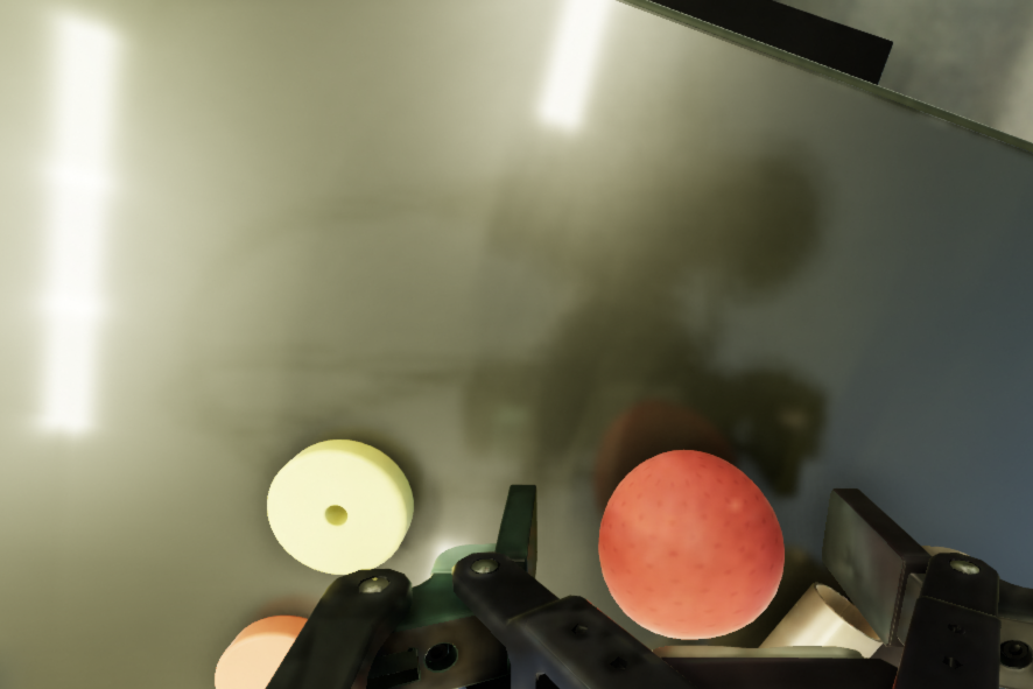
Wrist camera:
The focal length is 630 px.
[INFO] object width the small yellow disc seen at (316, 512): 3.7 centimetres
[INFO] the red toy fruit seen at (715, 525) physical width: 4.4 centimetres
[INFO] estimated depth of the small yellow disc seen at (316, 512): 16.8 centimetres
